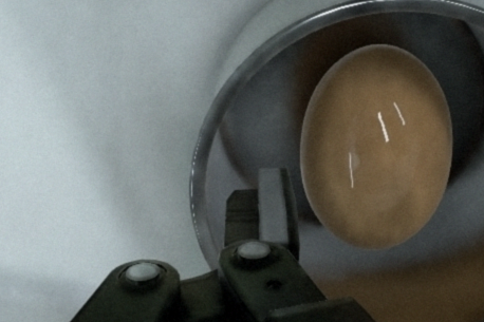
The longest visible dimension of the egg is 2.4 inches.
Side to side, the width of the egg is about 1.7 inches.
